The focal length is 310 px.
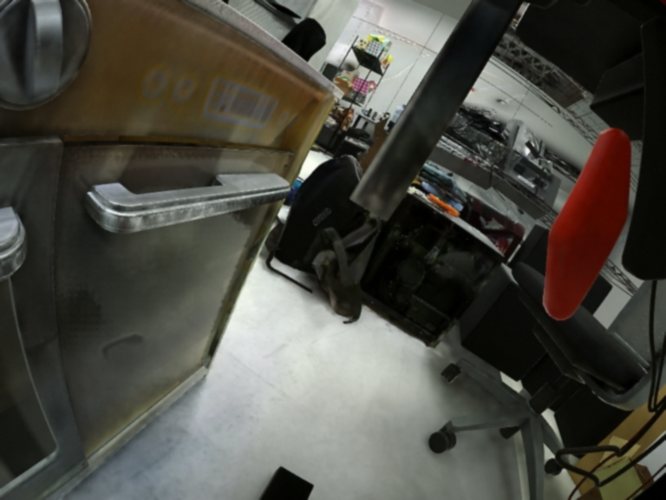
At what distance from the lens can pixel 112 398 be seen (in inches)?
11.12

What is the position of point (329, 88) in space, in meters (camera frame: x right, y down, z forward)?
(-0.005, -0.197, 0.348)

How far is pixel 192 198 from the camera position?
0.667 ft

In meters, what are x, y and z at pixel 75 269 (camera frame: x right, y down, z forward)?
(-0.178, 0.014, 0.165)

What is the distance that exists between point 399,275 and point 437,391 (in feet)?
1.407

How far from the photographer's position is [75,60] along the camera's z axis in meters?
0.084

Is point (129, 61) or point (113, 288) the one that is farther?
point (113, 288)

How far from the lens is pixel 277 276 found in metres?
1.033

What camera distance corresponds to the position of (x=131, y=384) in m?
0.313

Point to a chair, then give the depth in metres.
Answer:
[584,356], 0.465 metres

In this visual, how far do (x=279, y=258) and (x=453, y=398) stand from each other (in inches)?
30.59

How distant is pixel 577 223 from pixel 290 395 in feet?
2.160

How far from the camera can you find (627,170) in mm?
82

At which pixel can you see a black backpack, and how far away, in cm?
(341,260), 100.8 cm

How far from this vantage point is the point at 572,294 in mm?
101

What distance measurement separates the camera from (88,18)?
0.078m

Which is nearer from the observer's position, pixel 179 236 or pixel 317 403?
pixel 179 236

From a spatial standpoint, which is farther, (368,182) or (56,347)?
(56,347)

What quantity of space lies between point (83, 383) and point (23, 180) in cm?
22.8
